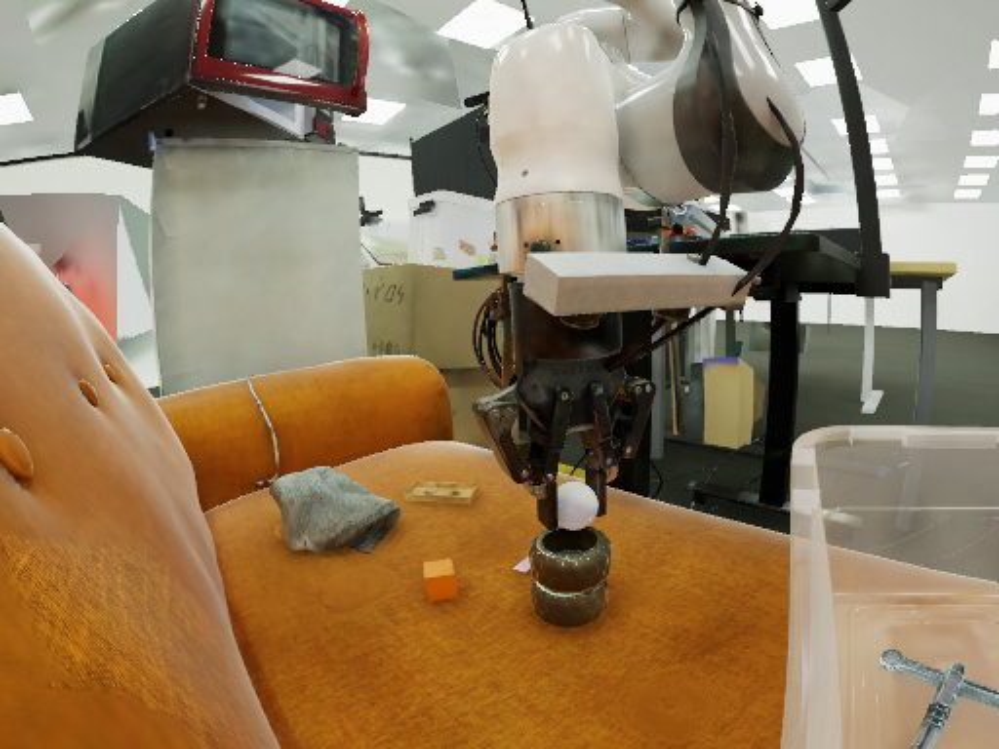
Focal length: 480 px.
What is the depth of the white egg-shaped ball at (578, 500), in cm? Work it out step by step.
True span: about 3.4 cm
Endpoints: (578, 482), (578, 528)
Span in pixels = 528 - 482 = 46 px
Distance = focal length * true span / span in pixels = 480 * 3.4 / 46 = 35.5 cm
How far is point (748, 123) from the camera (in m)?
0.213
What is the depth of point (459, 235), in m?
1.645
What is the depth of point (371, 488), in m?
0.620
